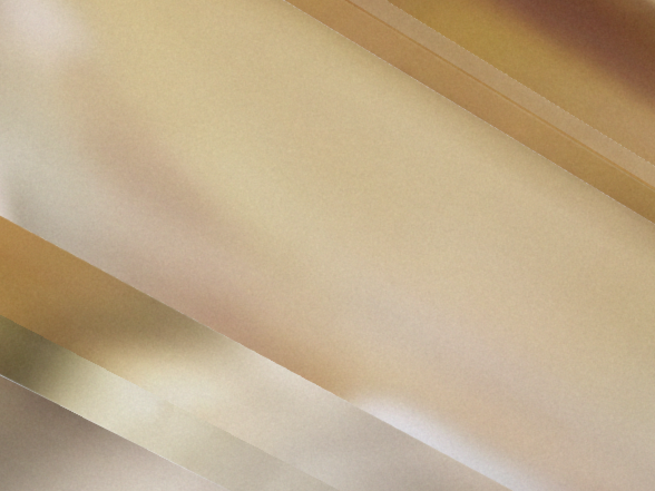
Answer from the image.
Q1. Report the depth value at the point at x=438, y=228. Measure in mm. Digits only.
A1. 405

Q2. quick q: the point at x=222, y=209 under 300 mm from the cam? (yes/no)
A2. No.

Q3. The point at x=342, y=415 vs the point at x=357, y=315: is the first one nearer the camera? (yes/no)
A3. Yes.

